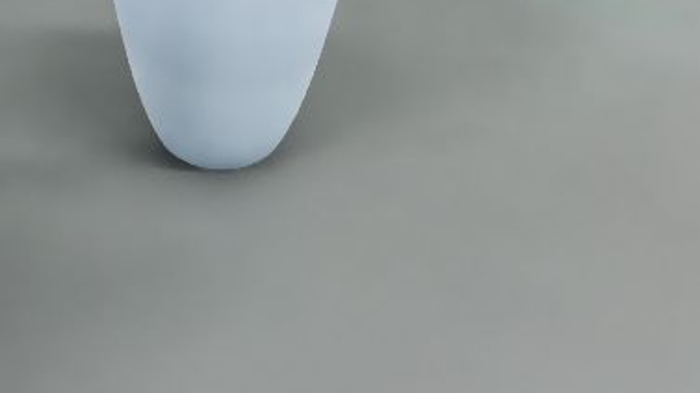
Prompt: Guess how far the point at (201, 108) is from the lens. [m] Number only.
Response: 0.143

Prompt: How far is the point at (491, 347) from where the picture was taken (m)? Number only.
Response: 0.160

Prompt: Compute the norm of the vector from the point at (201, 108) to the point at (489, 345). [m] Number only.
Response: 0.120

